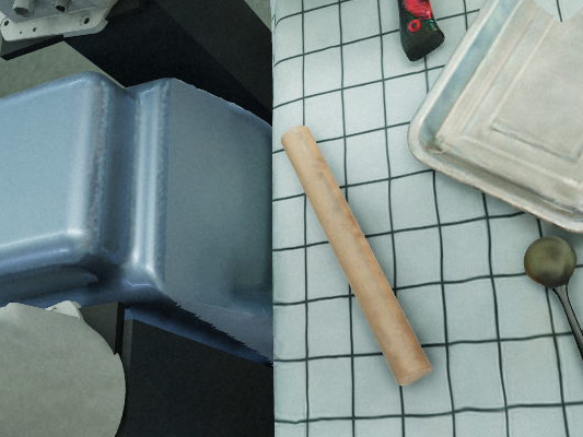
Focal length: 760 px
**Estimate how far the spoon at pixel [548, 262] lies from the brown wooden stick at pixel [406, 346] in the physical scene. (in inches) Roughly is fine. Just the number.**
5

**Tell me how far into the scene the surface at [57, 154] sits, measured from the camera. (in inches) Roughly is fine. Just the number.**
30

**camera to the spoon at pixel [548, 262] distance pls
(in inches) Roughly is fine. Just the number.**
21

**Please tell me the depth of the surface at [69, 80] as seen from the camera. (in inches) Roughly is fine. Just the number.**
32

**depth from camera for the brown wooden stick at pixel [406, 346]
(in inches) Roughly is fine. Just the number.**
22

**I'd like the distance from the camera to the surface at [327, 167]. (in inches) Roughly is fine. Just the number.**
25

